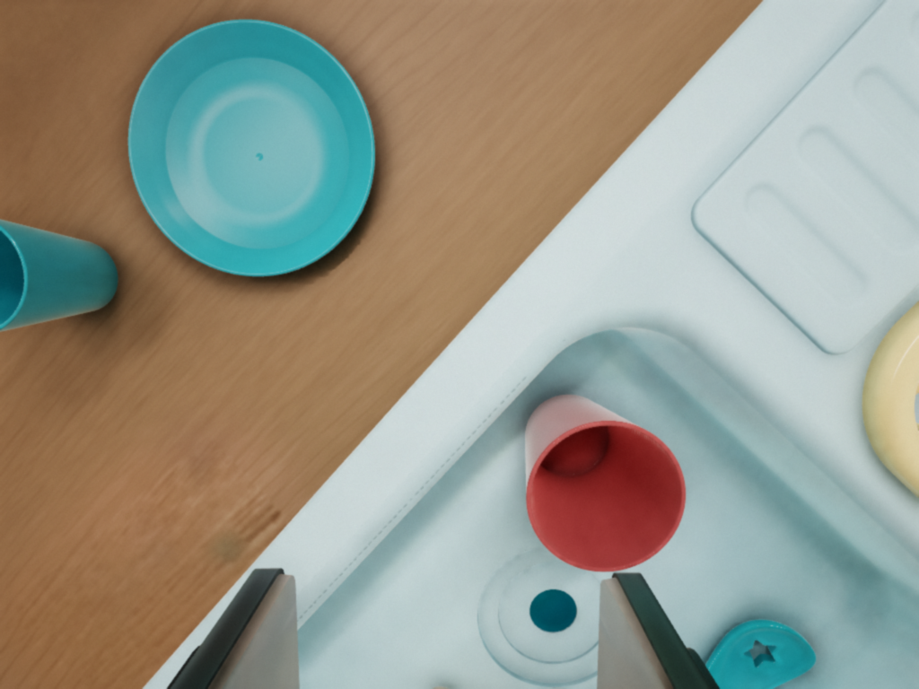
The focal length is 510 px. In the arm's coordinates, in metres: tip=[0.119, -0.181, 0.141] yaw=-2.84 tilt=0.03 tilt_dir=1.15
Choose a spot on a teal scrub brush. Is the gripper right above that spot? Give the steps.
Teal scrub brush: pixel (789, 656)
Going straight down, the gripper lands at: (457, 468)
Gap right in the picture ~ 0.123 m
Gap up in the picture ~ -0.070 m
Picture right, in the arm's axes = (cos(yaw), sin(yaw)) = (cos(-2.84), sin(-2.84)) = (-0.955, -0.297)
Picture up, in the arm's axes = (-sin(yaw), cos(yaw)) = (0.297, -0.955)
Move = gap right * picture right + gap up * picture up = 0.123 * (-0.955, -0.297) + (-0.070) * (0.297, -0.955) = (-0.138, 0.030) m
Target = tip + move = (0.119, -0.181) + (-0.138, 0.030) = (-0.019, -0.151) m
Length of the move = sqrt((-0.138)**2 + 0.030**2) = 0.141 m
Lined up (within 0.02 m)? 0.141 >= 0.02, so no
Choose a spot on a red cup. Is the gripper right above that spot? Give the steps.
Red cup: pixel (601, 457)
Going straight down, the gripper lands at: (457, 468)
Gap right in the picture ~ 0.052 m
Gap up in the picture ~ 0.006 m
Picture right, in the arm's axes = (cos(yaw), sin(yaw)) = (cos(-2.84), sin(-2.84)) = (-0.955, -0.297)
Picture up, in the arm's axes = (-sin(yaw), cos(yaw)) = (0.297, -0.955)
Move = gap right * picture right + gap up * picture up = 0.052 * (-0.955, -0.297) + 0.006 * (0.297, -0.955) = (-0.048, -0.021) m
Target = tip + move = (0.119, -0.181) + (-0.048, -0.021) = (0.071, -0.202) m
Length of the move = sqrt((-0.048)**2 + (-0.021)**2) = 0.052 m
Lined up (within 0.02 m)? 0.052 >= 0.02, so no
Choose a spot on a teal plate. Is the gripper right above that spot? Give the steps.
Teal plate: pixel (272, 151)
Going straight down, the gripper lands at: (457, 468)
Gap right in the picture ~ -0.078 m
Gap up in the picture ~ 0.122 m
Picture right, in the arm's axes = (cos(yaw), sin(yaw)) = (cos(-2.84), sin(-2.84)) = (-0.955, -0.297)
Picture up, in the arm's axes = (-sin(yaw), cos(yaw)) = (0.297, -0.955)
Move = gap right * picture right + gap up * picture up = -0.078 * (-0.955, -0.297) + 0.122 * (0.297, -0.955) = (0.111, -0.093) m
Target = tip + move = (0.119, -0.181) + (0.111, -0.093) = (0.230, -0.274) m
Length of the move = sqrt(0.111**2 + (-0.093)**2) = 0.145 m
Lined up (within 0.02 m)? 0.145 >= 0.02, so no
